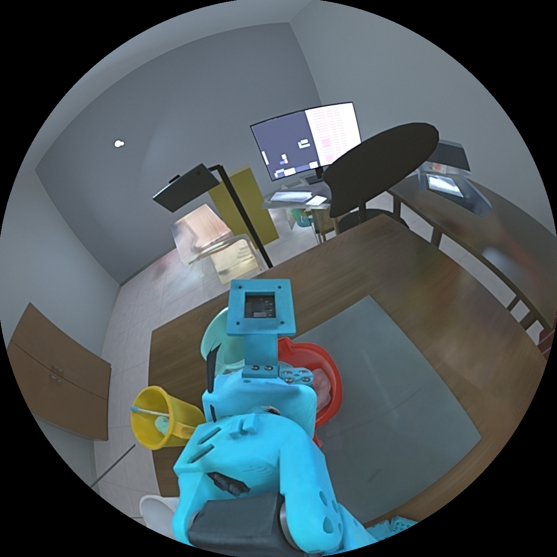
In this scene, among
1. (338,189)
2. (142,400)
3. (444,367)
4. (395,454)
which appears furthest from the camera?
(338,189)

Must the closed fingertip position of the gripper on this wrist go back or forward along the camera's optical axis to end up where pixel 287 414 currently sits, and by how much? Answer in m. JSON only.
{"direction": "back", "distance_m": 0.099}

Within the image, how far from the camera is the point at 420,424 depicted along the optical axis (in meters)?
0.19

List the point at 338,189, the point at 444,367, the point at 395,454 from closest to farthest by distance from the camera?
the point at 395,454 → the point at 444,367 → the point at 338,189

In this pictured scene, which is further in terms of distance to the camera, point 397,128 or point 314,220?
point 314,220

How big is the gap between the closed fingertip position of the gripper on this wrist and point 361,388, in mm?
197

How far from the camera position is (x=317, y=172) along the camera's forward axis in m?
1.01

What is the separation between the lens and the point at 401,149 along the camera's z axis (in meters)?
0.42

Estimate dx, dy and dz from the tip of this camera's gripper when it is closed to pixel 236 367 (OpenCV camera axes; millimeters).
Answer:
(-58, 37, 59)

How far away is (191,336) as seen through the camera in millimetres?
480

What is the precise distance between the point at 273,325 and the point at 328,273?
15.12 inches

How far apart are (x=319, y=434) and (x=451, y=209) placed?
2.867ft

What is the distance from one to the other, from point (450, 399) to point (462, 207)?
759mm

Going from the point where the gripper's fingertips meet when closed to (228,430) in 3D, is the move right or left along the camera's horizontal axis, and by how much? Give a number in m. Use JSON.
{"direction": "left", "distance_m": 0.023}

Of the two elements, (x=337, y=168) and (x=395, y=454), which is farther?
(x=337, y=168)

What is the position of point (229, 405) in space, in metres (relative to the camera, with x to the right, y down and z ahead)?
(-0.027, 0.070, 0.089)

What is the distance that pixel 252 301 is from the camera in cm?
13.8

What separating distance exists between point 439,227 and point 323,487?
0.77 meters

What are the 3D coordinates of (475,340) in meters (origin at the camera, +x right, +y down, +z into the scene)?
(0.390, 0.124, 0.227)

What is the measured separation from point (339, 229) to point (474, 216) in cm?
70.9

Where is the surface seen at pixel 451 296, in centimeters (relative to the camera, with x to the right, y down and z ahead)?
(38.5, 3.9, 30.9)

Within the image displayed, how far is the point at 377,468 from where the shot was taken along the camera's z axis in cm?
16.8

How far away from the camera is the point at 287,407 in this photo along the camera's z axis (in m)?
0.09

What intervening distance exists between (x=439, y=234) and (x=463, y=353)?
511mm

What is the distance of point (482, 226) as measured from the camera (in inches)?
16.38

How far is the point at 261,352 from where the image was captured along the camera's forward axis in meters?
0.11

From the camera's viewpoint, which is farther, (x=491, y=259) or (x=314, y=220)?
(x=314, y=220)
